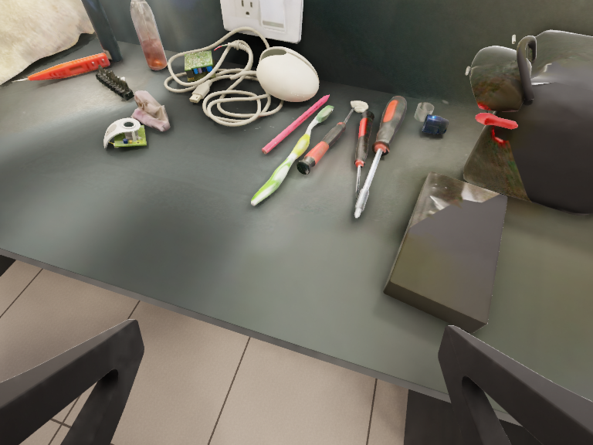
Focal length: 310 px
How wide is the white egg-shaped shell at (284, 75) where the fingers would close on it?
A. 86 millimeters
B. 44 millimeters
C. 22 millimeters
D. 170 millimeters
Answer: A
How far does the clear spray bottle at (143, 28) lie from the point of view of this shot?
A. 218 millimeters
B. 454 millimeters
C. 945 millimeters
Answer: B
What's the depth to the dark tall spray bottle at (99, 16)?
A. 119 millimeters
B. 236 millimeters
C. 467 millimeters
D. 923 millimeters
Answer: C
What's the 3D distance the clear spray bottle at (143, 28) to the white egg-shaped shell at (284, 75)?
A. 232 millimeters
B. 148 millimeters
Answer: A
